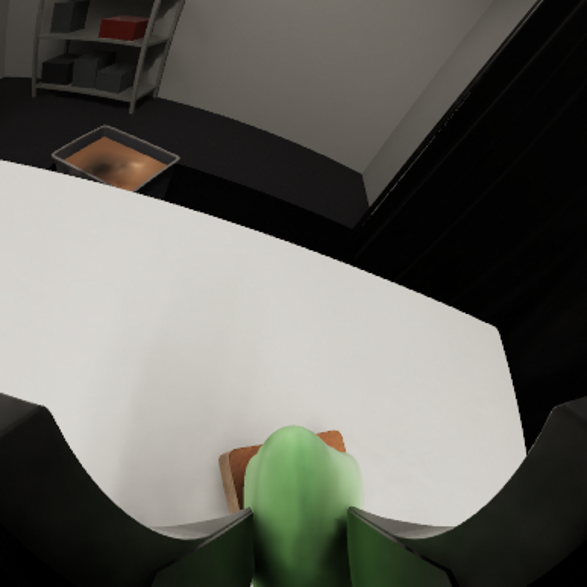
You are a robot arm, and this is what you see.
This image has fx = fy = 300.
Question: Compute the depth of the surface at (425, 217) in camera coordinates. (in centimeters) Leave out the unit.
Answer: 113.0

Question: Estimate the distance between the camera and the green block at (290, 499). (in centimeters) Leave out the unit.
Answer: 7.2

Question: Find the depth of the crate at (160, 187). (in centimeters) Leave out the unit.
Answer: 117.2

